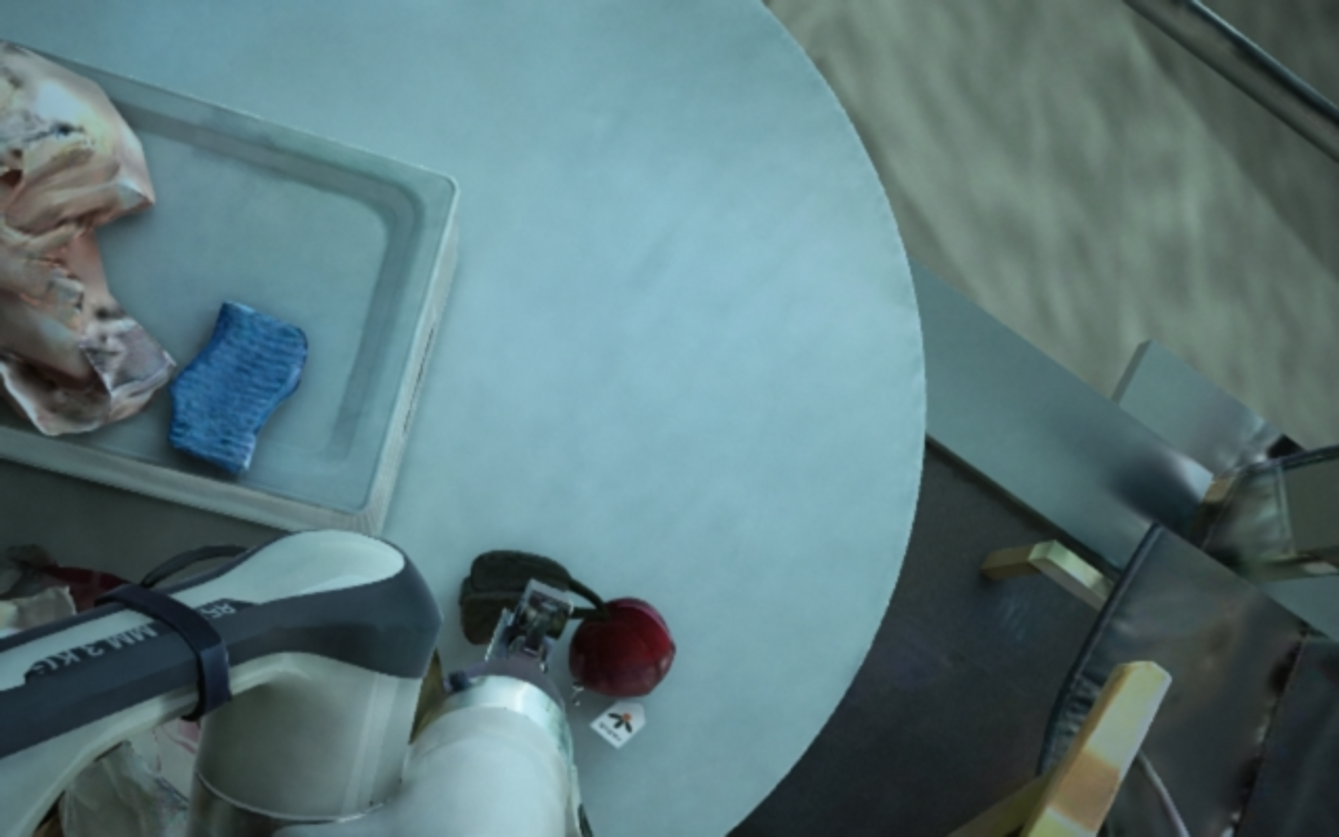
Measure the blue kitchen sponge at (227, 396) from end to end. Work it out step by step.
Real size ≈ 11.0 cm
Endpoints: (192, 454), (275, 318)
Size in pixels = √((275 - 192)² + (454 - 318)²) = 159 px
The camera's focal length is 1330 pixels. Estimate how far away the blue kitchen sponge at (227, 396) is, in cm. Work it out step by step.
Distance from the camera = focal length · real size / size in pixels = 1330 · 11.0 / 159 = 92.0 cm
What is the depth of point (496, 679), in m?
0.72
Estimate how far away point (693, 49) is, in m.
1.24
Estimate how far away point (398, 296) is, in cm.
96.2
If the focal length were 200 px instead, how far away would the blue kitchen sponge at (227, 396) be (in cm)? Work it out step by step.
Distance from the camera = focal length · real size / size in pixels = 200 · 11.0 / 159 = 13.8 cm
